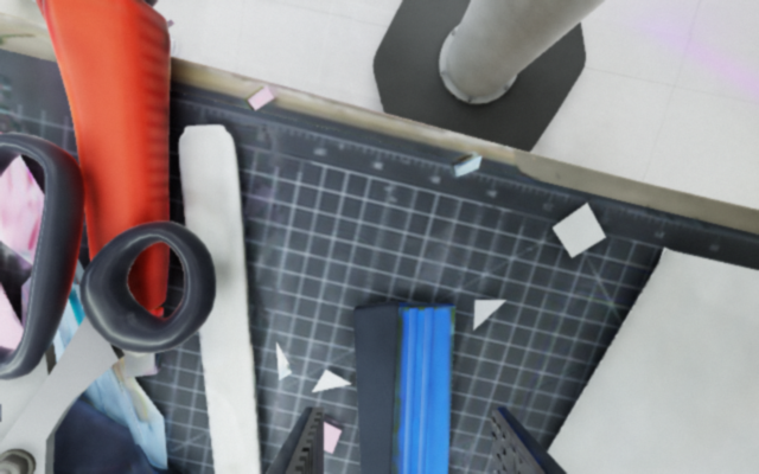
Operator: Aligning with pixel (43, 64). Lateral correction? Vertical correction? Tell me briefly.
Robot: Go 149 mm left and 147 mm up.
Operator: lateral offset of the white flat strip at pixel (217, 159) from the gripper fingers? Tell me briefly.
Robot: Roughly 77 mm left for the white flat strip.
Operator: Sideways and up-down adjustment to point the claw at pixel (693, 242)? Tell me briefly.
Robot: About 129 mm right and 74 mm up.
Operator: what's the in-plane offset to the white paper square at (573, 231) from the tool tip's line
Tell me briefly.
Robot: 74 mm right and 78 mm up, then it's aligned.
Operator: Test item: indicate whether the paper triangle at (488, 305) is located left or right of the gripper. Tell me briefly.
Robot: I'd say right.
